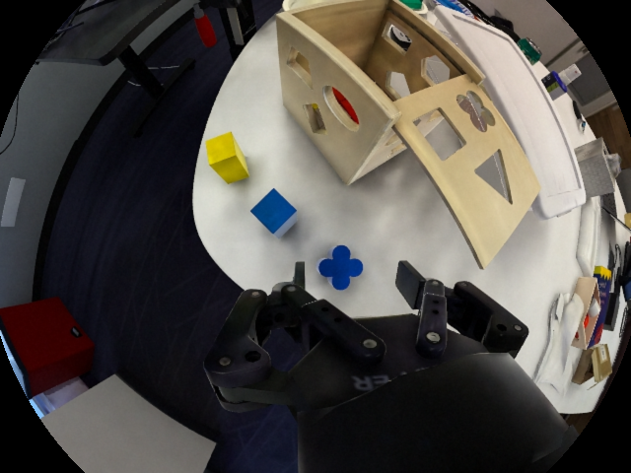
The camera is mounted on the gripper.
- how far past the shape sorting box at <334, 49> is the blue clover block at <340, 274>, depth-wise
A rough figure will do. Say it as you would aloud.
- Four inches
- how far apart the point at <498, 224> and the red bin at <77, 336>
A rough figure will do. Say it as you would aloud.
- Seventy-four inches
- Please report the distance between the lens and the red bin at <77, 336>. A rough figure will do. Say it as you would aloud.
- Thirty inches
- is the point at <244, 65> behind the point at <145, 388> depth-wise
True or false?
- False
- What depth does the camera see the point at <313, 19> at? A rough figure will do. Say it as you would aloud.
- Five inches
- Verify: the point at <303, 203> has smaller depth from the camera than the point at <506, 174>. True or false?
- False
